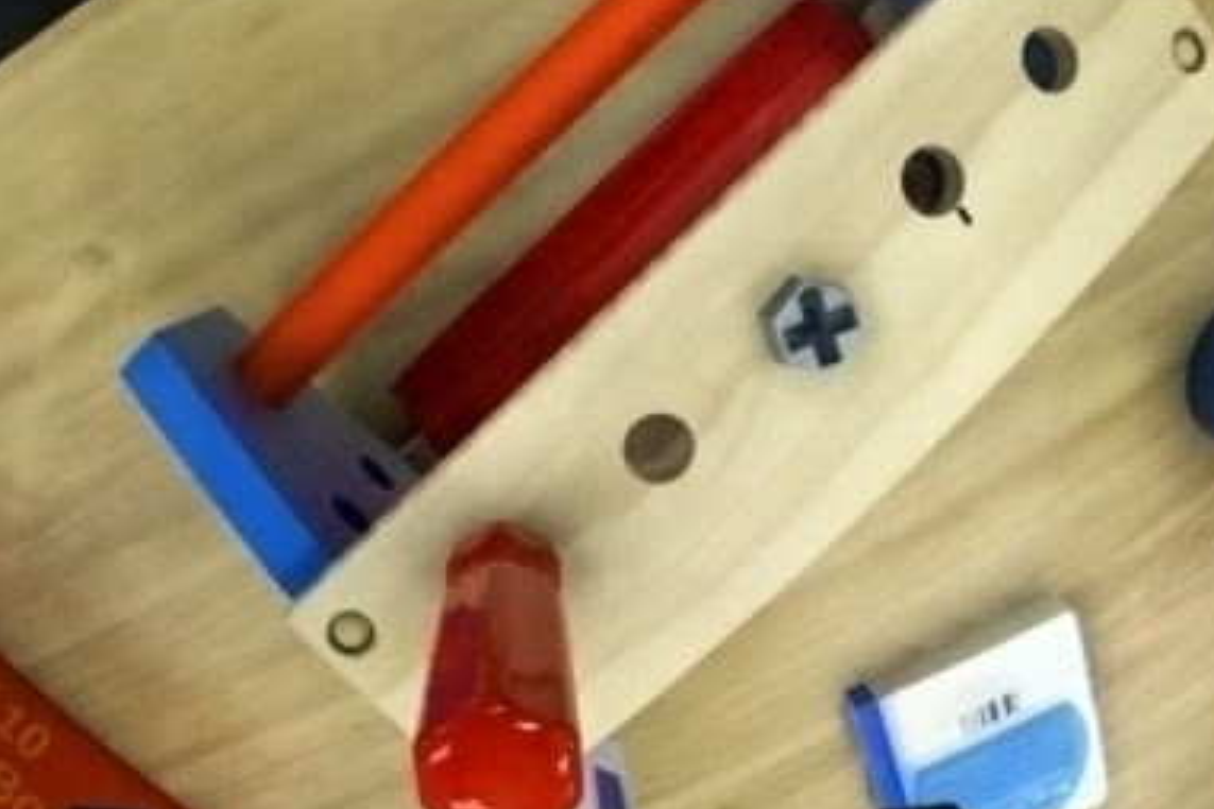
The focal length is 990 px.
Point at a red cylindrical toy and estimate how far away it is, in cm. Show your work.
Pixel: (495, 619)
Opposite edges: (424, 681), (576, 681)
Size in pixels = 576 - 424 = 152 px
Real size ≈ 2.3 cm
Depth = focal length * real size / size in pixels = 990 * 2.3 / 152 = 15.0 cm
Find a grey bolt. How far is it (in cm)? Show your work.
Pixel: (833, 329)
Opposite edges: (758, 315), (863, 333)
Size in pixels = sqrt((863 - 758)^2 + (333 - 315)^2) = 107 px
Real size ≈ 2.1 cm
Depth = focal length * real size / size in pixels = 990 * 2.1 / 107 = 19.4 cm
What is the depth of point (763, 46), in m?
0.294
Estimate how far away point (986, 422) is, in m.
0.318
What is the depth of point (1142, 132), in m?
0.185
